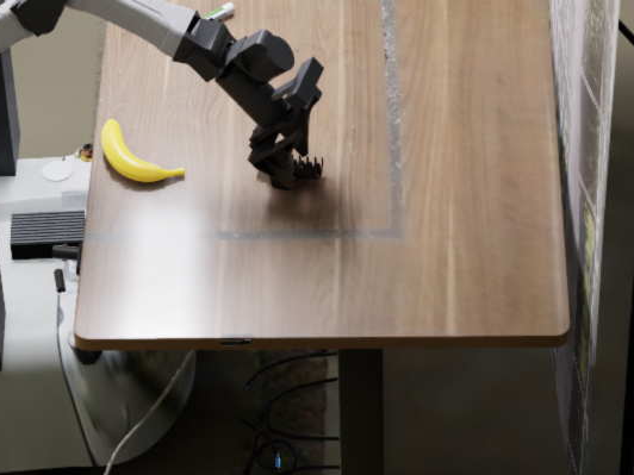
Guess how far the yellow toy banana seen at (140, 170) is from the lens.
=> 14.8 feet
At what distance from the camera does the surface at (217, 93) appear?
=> 15.3 feet
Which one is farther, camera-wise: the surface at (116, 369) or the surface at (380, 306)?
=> The surface at (116, 369)
